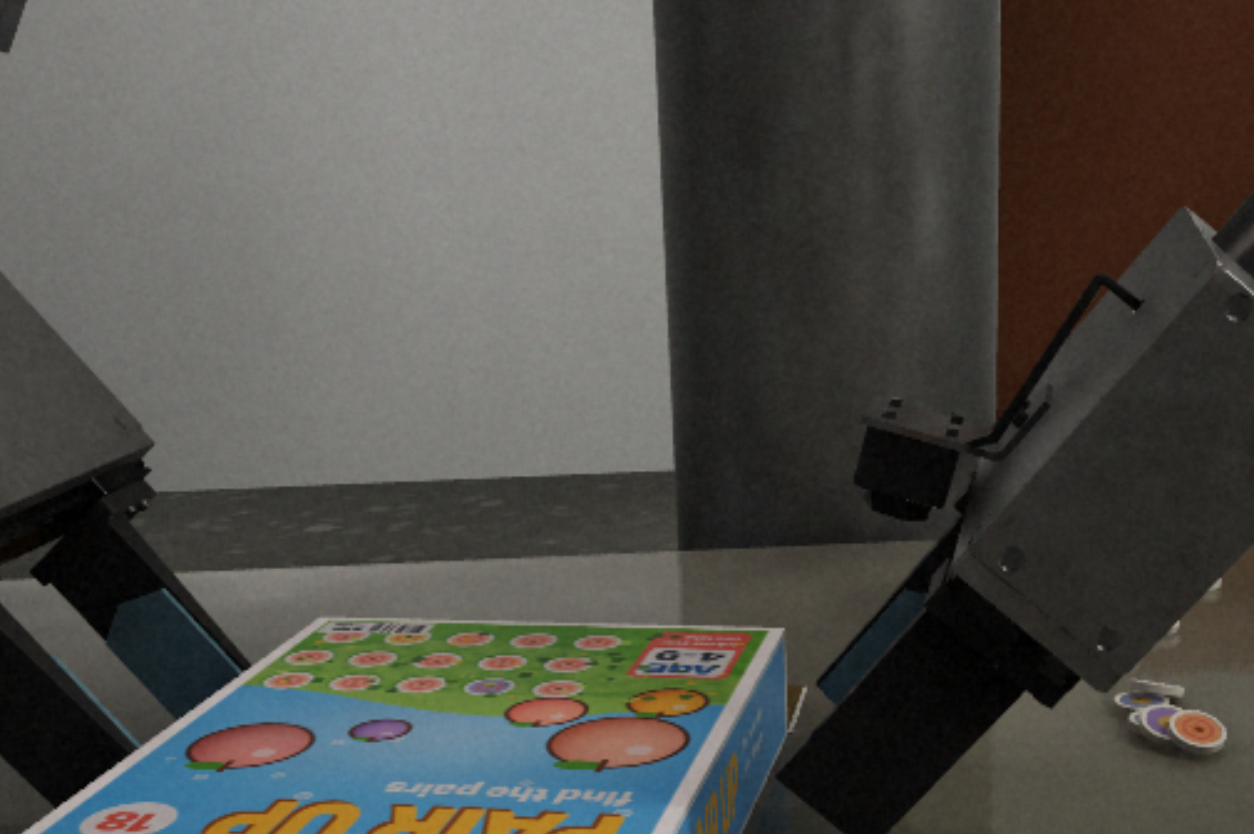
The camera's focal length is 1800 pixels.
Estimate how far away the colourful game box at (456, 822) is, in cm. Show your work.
Real size ≈ 16.8 cm
Edges: (50, 813), (742, 829)
Apparent size = √((742 - 50)² + (829 - 813)²) = 692 px
Distance = focal length · real size / apparent size = 1800 · 16.8 / 692 = 43.7 cm
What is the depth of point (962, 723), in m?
0.432
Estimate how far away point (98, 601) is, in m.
0.553
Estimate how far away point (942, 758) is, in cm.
43.7
